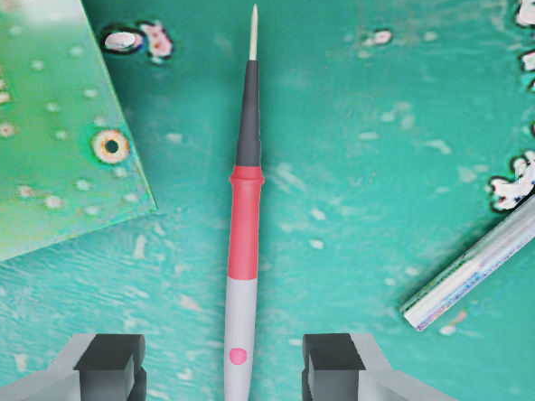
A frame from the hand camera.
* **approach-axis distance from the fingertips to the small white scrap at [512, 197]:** 45 mm
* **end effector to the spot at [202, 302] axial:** 49 mm
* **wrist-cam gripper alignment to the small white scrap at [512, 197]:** 88 mm to the right, 29 mm up
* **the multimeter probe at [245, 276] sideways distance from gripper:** 5 mm to the right
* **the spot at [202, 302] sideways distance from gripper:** 9 mm to the left
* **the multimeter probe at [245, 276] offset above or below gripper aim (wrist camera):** 5 mm up
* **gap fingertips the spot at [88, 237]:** 70 mm
